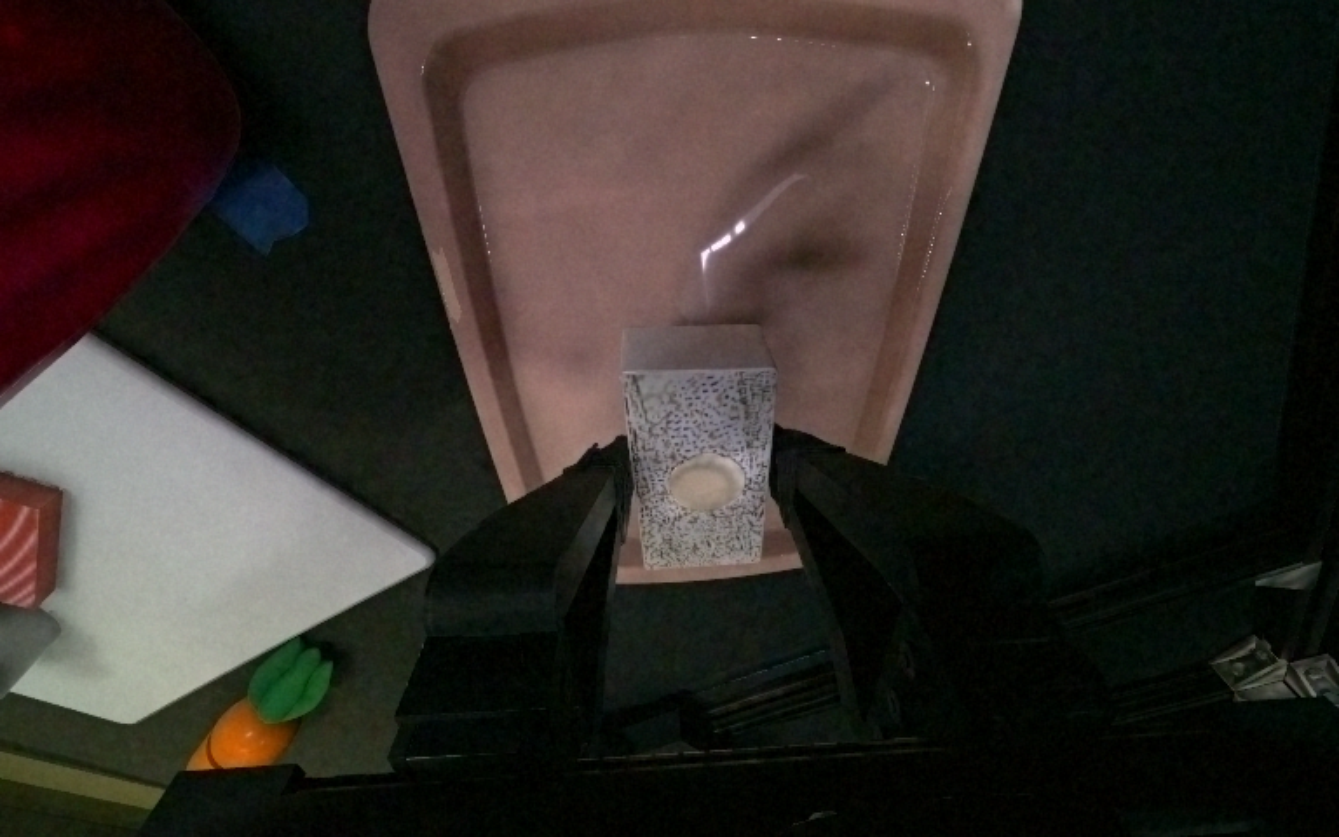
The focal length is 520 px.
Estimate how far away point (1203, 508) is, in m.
0.255
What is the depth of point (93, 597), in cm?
24.1
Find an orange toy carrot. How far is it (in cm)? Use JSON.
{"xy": [253, 743], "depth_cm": 28.3}
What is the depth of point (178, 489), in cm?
20.1
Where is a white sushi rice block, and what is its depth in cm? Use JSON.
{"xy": [701, 394], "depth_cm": 11.9}
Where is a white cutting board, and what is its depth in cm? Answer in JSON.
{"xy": [171, 592], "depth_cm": 24.1}
